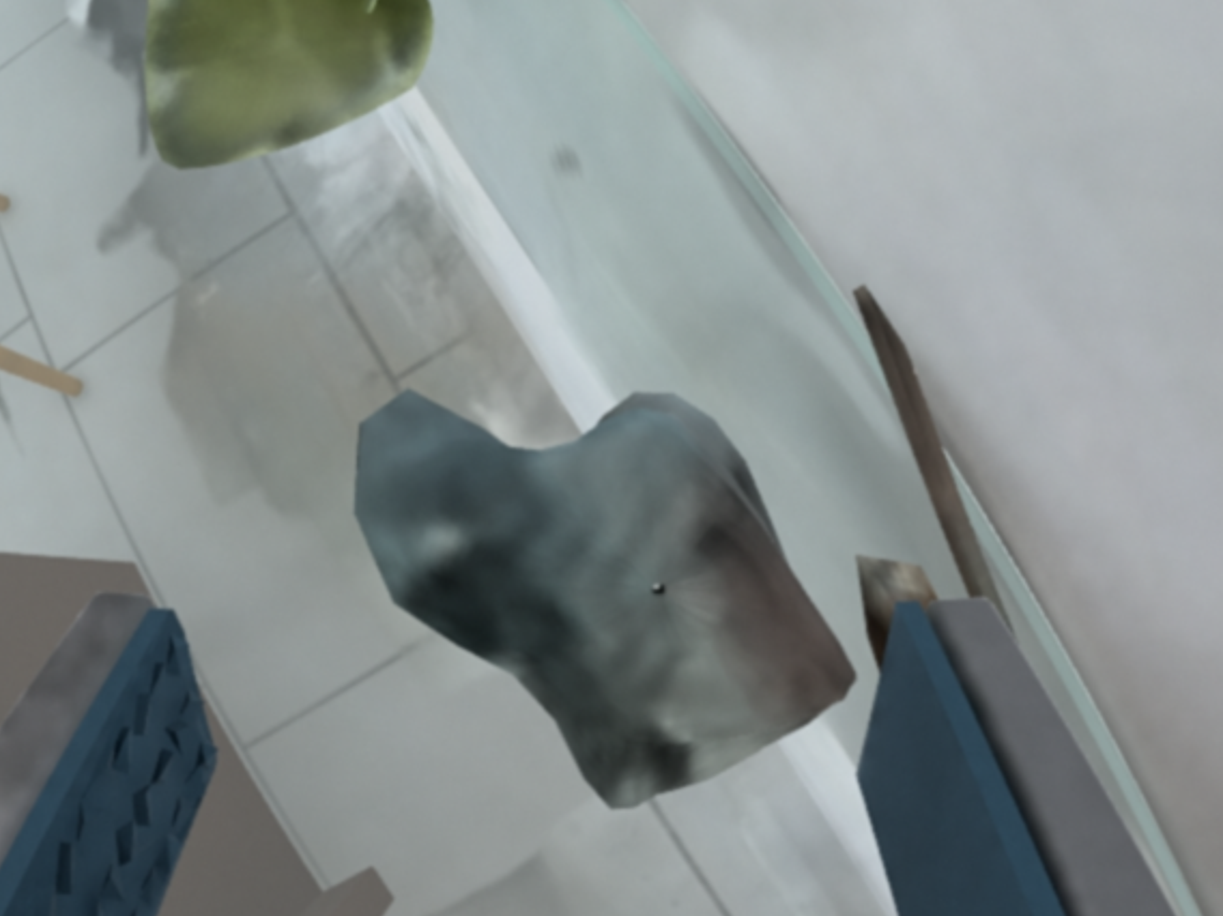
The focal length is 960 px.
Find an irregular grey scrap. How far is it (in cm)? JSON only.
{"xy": [654, 484], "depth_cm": 12.7}
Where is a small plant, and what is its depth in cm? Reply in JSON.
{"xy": [267, 61], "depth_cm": 14.3}
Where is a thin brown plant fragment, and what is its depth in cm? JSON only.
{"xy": [916, 407], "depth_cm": 13.1}
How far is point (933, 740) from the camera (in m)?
0.064
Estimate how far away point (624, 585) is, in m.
0.124
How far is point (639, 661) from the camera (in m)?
0.122
